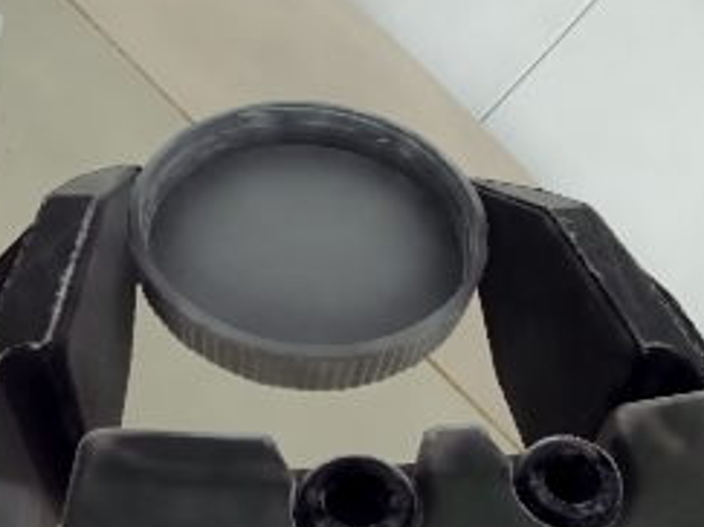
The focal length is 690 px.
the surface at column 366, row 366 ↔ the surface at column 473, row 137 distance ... 61.3 centimeters
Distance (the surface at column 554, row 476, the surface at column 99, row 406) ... 5.3 centimeters
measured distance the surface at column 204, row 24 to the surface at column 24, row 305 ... 42.2 centimeters
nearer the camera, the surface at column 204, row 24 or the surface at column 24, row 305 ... the surface at column 24, row 305
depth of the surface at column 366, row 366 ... 8.2 centimeters
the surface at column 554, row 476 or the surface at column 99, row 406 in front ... the surface at column 554, row 476
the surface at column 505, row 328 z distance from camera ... 9.4 centimeters
